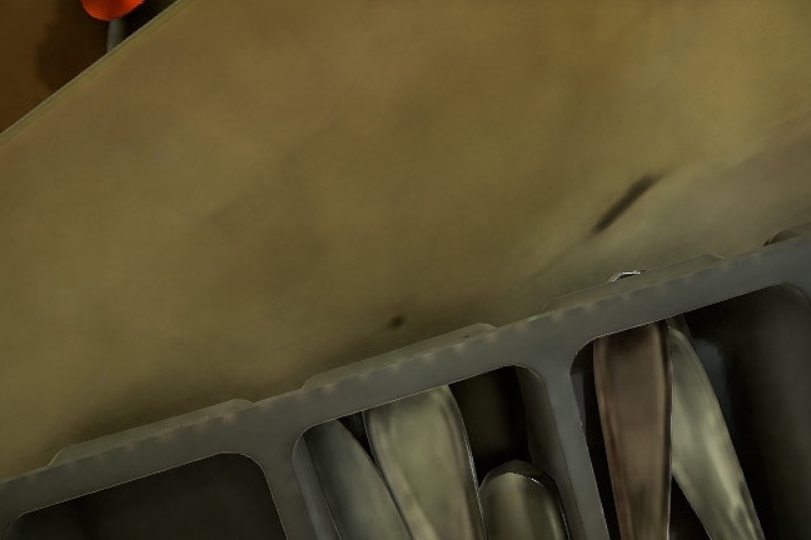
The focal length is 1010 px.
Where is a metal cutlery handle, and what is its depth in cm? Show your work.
Location: (700, 440)
Opposite edges: (672, 448), (727, 429)
Apparent span = √((727 − 672)² + (448 − 429)²) = 58 px
Real span ≈ 1.5 cm
Depth = focal length × real span / apparent span = 1010 × 1.5 / 58 = 26.1 cm
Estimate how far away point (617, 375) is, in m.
0.256
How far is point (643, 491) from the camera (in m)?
0.258
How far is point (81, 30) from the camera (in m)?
0.453
